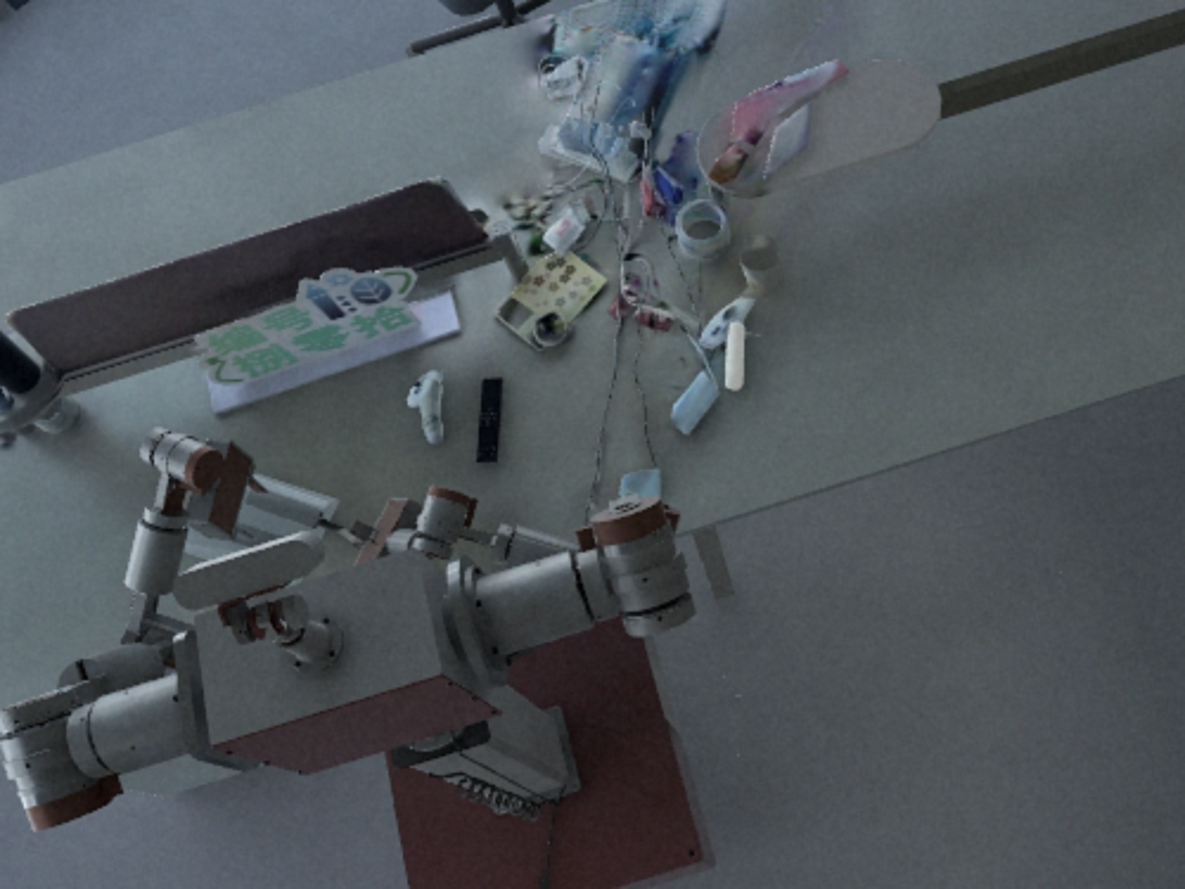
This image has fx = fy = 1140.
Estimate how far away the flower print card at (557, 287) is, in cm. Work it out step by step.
Physical span ≈ 13.2 cm
Endpoints: (539, 312), (580, 259)
Span in the image = √((580 - 539)² + (312 - 259)²) = 67 px
Distance from the camera = focal length · physical span / span in the image = 1140 · 13.2 / 67 = 224.6 cm
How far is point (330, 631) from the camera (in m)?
1.356
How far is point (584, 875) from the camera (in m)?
2.226
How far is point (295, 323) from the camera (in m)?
2.047
